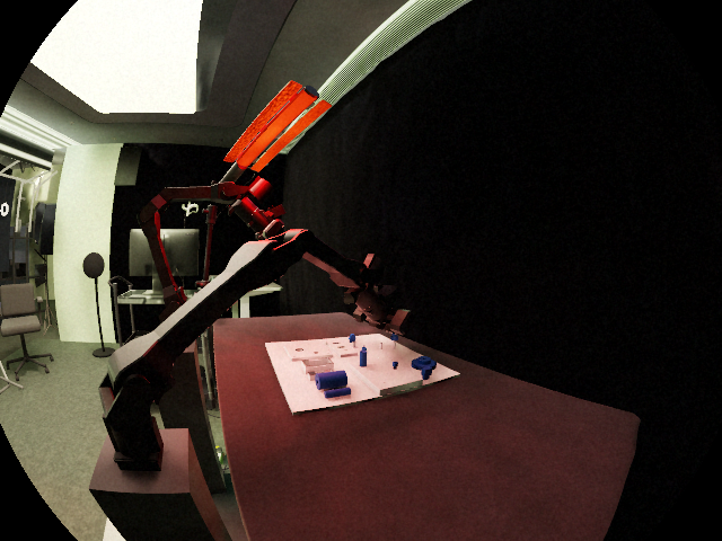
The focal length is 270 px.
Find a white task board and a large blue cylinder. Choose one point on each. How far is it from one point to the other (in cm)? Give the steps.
White task board: at (302, 396), depth ~ 45.6 cm
Large blue cylinder: at (336, 382), depth ~ 48.8 cm
Difference in the image plane ~ 6.3 cm
Depth difference = 48.8 - 45.6 = 3.2 cm
Total distance = sqrt(difference in the image plane**2 + depth difference**2) = sqrt(6.3**2 + 3.2**2) = 7.1 cm
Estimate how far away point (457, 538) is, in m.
0.158
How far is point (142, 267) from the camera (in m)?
1.428
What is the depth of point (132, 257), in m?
1.382
